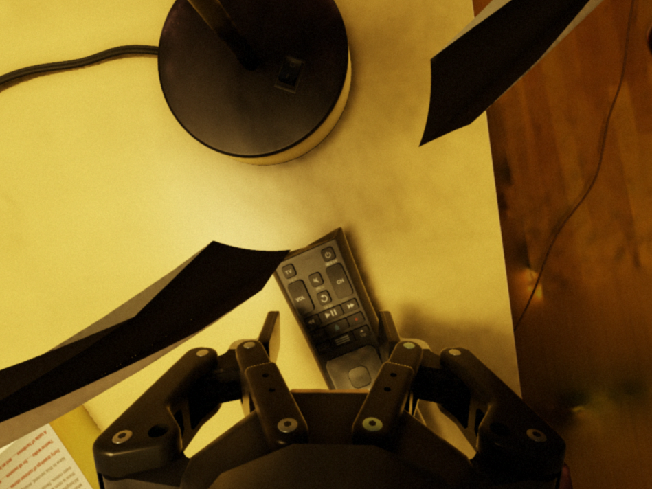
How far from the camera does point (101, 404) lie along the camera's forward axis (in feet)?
0.923

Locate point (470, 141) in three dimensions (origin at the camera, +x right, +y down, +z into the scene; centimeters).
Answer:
(9.3, -6.7, 23.7)

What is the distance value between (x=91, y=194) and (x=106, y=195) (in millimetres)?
12

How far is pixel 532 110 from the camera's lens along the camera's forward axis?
1229 mm

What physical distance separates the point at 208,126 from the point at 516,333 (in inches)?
52.65

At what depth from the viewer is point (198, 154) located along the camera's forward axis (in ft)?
0.852

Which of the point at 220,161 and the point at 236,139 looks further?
the point at 220,161

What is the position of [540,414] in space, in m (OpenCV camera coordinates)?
(0.745, 0.590, 1.289)

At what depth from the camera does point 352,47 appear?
0.795 feet

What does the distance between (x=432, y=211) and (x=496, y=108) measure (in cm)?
120.1

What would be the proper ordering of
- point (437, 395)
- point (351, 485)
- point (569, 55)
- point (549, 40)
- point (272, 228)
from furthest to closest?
point (569, 55) → point (272, 228) → point (437, 395) → point (351, 485) → point (549, 40)

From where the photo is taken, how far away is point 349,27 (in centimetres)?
24.2

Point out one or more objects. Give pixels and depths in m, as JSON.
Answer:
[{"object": "table lamp", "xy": [284, 98], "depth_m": 0.220}, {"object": "lamp power cord", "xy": [17, 73], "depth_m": 0.265}]

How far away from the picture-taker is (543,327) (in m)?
1.269

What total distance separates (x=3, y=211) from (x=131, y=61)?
15.0 centimetres

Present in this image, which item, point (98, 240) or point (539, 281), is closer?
point (98, 240)

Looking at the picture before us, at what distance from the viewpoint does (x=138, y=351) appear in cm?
1.9

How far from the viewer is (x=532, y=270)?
49.67 inches
